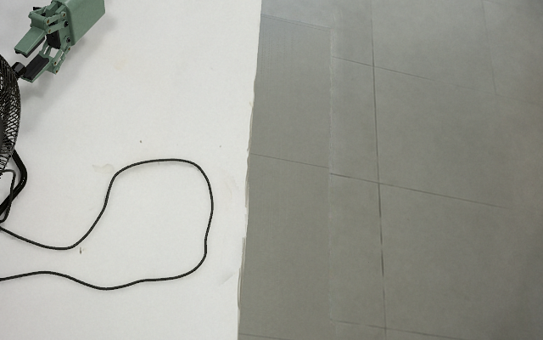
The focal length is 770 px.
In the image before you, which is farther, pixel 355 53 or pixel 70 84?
pixel 355 53

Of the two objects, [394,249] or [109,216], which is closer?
[109,216]

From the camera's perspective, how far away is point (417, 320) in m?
2.319

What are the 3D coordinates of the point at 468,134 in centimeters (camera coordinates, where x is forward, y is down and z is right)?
(277.4, -12.6, 70.7)

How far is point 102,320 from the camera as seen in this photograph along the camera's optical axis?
1.212 m

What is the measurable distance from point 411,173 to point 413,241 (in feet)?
0.849

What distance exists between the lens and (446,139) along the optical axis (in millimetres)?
2731

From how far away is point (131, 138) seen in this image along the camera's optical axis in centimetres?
140.2

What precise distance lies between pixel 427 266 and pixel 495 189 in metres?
0.443

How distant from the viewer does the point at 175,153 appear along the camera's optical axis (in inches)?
55.52

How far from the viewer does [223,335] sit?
125.5 cm

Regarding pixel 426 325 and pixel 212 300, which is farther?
pixel 426 325

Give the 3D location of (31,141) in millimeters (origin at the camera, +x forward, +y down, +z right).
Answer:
(1342, -49, -415)

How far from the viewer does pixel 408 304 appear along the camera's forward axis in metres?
2.337

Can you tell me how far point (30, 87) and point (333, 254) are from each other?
121.4 centimetres

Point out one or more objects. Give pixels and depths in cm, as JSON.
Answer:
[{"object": "black tube stand", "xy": [21, 167], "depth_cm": 128.9}]

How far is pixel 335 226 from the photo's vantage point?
241.1 cm

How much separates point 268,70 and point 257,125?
24.0cm
